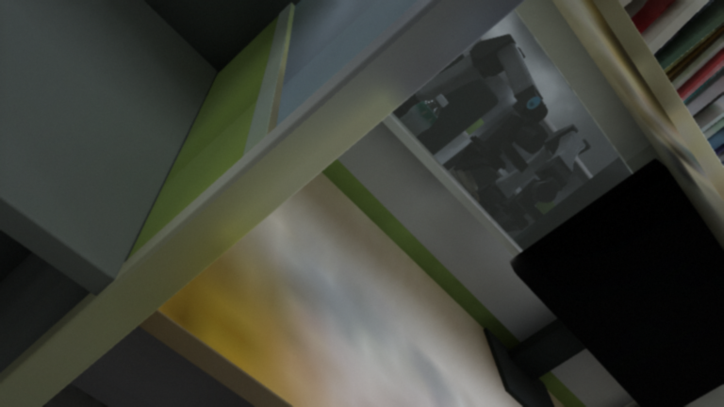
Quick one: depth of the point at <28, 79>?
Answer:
0.568 m
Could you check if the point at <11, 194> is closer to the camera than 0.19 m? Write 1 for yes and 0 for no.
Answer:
0
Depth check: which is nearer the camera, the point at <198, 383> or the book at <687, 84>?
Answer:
The book at <687, 84>
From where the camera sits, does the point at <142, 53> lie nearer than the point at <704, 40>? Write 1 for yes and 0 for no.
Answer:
1
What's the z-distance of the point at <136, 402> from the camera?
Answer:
1.344 m
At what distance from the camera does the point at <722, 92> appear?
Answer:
1.177 m
